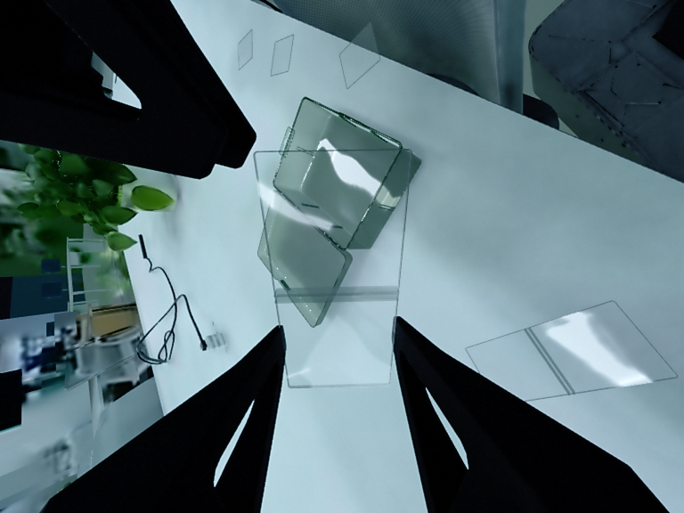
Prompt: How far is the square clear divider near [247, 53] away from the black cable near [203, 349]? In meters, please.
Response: ~0.590 meters

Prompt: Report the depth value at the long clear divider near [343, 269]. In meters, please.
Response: ~0.094 meters

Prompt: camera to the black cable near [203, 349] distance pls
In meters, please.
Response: ~0.519 meters

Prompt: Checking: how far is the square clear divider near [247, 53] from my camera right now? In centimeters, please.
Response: ~45.4 centimeters

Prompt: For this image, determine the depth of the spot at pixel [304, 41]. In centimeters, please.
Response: ~35.7 centimeters

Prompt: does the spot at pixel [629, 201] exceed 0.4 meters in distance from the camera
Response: no

